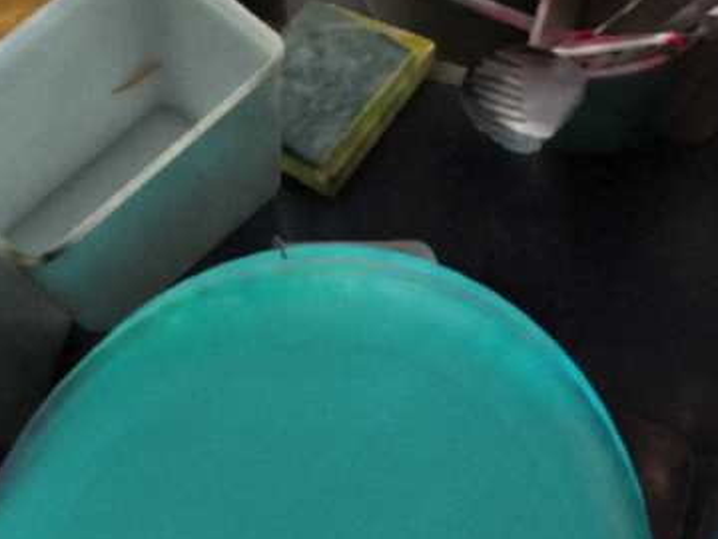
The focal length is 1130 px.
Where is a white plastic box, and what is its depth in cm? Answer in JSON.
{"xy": [30, 158], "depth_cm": 60.1}
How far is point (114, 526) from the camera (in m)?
0.336
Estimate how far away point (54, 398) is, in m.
0.360
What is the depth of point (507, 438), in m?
0.356
